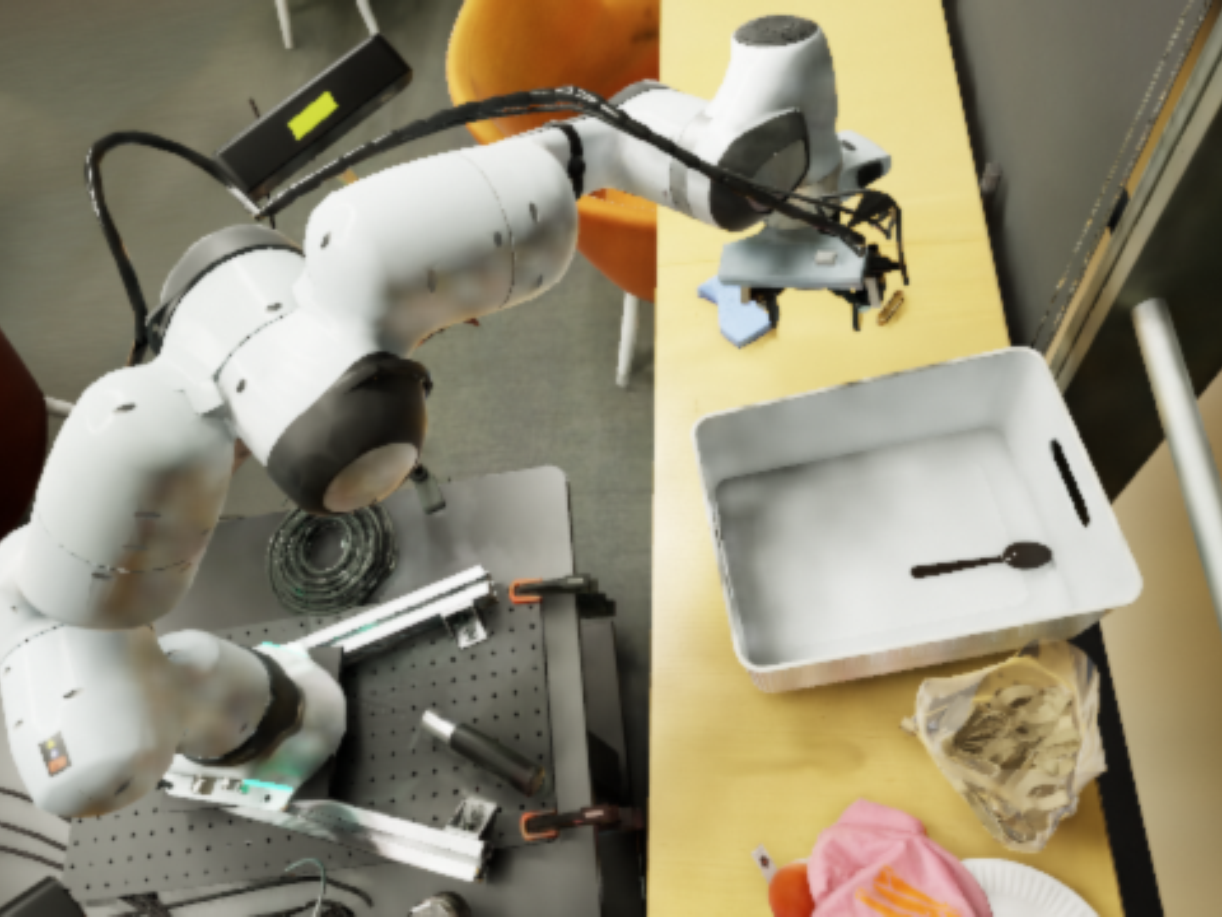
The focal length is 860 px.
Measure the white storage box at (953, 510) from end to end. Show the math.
Physical size ≈ 40.9 cm
Endpoints: (715, 561), (1099, 480)
Apparent size = √((1099 − 715)² + (561 − 480)²) = 392 px
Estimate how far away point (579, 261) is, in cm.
224.0
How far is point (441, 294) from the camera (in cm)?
54.2
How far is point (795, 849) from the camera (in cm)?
89.2
